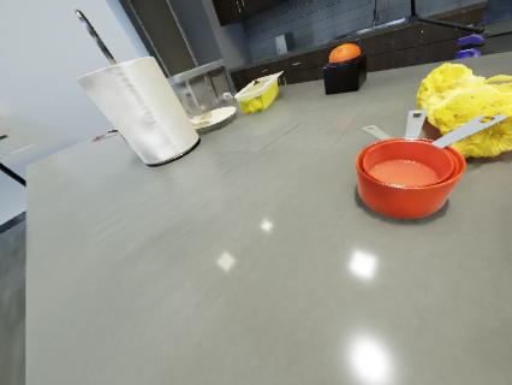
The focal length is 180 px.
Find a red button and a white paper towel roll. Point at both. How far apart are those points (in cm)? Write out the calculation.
Red button: pixel (345, 64), depth ~ 50.3 cm
White paper towel roll: pixel (165, 123), depth ~ 44.6 cm
Gap in the image plane ~ 49.5 cm
Depth gap = 50.3 - 44.6 = 5.7 cm
Straight-line distance = sqrt(gap in the image plane**2 + depth gap**2) = sqrt(49.5**2 + 5.7**2) = 49.8 cm
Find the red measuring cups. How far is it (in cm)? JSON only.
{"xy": [398, 196], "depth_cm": 17.2}
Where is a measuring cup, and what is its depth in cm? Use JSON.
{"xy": [381, 160], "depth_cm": 23.1}
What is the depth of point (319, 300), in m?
0.16
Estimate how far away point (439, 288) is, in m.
0.14
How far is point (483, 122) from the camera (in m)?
0.20
